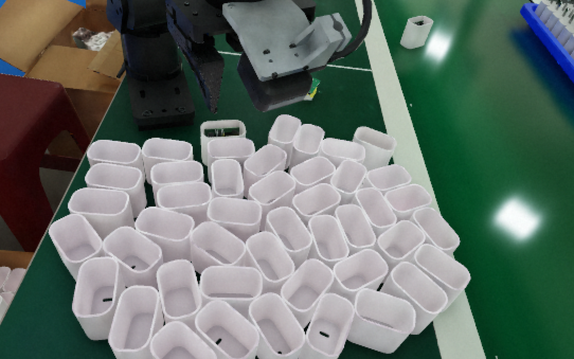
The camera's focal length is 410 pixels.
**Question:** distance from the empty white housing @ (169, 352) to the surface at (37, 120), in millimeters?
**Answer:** About 764 mm.

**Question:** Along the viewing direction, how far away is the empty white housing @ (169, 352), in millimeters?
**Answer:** About 318 mm.

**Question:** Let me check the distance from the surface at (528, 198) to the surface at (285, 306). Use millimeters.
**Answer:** About 353 mm.

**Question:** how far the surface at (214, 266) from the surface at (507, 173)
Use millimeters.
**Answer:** About 397 mm.

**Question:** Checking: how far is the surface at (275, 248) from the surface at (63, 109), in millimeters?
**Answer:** About 833 mm.

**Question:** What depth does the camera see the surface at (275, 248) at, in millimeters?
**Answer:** About 356 mm.

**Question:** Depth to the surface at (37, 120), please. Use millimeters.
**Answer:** About 880 mm.

